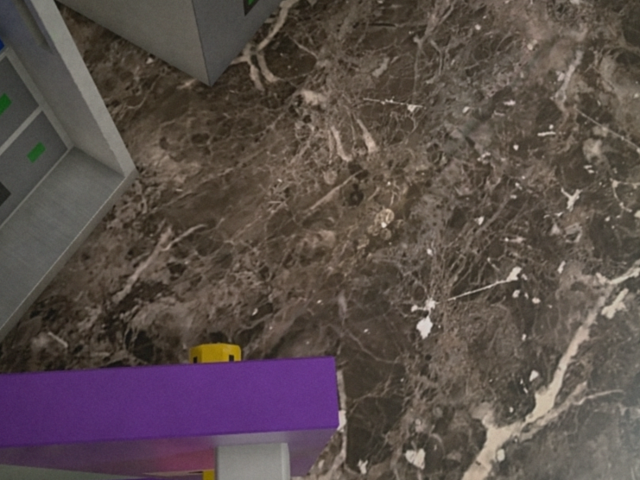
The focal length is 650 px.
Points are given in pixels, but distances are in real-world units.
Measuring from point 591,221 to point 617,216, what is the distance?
15 millimetres

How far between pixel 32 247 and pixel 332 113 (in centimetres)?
17.8

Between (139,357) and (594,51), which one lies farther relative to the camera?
(594,51)

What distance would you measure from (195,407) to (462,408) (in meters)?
0.268

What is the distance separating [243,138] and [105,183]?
3.14 inches

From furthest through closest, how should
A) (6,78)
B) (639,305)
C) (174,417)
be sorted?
(639,305)
(6,78)
(174,417)

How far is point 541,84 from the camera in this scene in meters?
0.388

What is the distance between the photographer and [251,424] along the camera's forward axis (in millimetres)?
72

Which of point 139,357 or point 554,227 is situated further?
point 554,227

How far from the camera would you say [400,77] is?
15.22 inches

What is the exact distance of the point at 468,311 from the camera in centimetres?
33.6

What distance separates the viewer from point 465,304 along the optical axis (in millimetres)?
338

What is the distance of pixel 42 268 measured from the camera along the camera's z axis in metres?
0.326

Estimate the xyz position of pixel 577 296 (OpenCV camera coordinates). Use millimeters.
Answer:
(134, 29, 342)

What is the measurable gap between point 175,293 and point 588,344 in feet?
0.694

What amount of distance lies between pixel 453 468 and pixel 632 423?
0.091 m

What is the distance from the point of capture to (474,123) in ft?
1.237

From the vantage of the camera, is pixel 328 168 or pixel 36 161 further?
pixel 328 168

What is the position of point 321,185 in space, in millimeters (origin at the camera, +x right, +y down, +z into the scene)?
(1, -30, 359)

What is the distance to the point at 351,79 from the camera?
0.385m

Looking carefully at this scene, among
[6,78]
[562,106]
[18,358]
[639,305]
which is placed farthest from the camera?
[562,106]

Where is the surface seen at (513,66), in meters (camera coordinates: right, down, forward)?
(0.117, -0.105, 0.392)

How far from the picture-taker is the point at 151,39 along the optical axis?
14.57 inches
